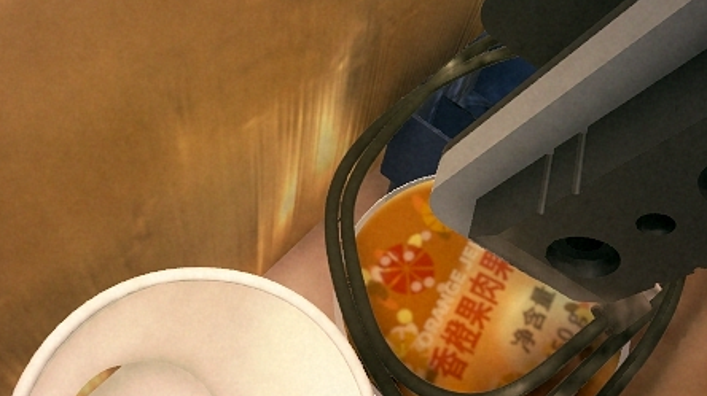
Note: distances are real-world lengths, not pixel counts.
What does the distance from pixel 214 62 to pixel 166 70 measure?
1.3 centimetres

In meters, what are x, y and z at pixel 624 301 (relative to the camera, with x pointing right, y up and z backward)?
(0.075, -0.028, -0.187)

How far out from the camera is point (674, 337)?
204mm

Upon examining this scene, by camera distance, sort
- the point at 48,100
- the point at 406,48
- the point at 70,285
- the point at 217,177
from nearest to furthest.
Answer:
1. the point at 48,100
2. the point at 70,285
3. the point at 217,177
4. the point at 406,48

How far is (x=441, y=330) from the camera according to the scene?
0.613 ft

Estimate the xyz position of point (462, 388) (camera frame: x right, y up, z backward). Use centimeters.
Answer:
(2.9, -5.1, -17.9)

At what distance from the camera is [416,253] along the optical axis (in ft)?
0.65

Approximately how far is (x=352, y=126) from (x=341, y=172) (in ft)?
0.09

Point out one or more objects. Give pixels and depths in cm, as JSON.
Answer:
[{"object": "black cable", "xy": [658, 307], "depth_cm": 19.0}]

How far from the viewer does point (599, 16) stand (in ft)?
0.29

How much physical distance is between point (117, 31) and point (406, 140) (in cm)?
12.7

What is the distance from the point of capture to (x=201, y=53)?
144 millimetres

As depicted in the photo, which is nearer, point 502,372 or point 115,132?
point 115,132

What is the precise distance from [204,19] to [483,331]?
0.363 feet

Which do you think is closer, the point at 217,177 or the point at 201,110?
the point at 201,110

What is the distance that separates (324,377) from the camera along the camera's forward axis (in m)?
0.15

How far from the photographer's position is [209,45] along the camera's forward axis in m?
0.14

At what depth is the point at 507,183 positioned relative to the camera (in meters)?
0.07
